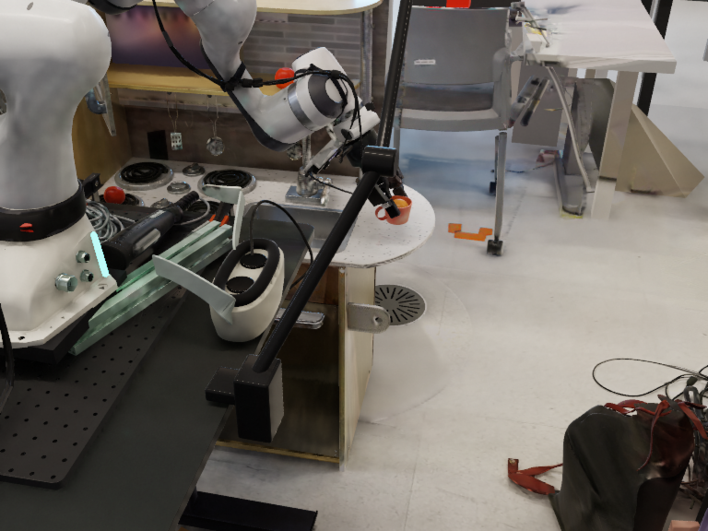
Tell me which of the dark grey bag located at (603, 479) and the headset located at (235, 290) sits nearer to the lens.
headset
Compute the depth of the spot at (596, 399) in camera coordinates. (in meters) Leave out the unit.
2.04
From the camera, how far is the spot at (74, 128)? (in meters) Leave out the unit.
1.65
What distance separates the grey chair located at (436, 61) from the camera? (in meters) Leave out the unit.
2.28
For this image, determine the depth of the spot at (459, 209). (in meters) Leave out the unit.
2.93
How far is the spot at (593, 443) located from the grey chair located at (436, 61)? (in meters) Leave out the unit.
1.25
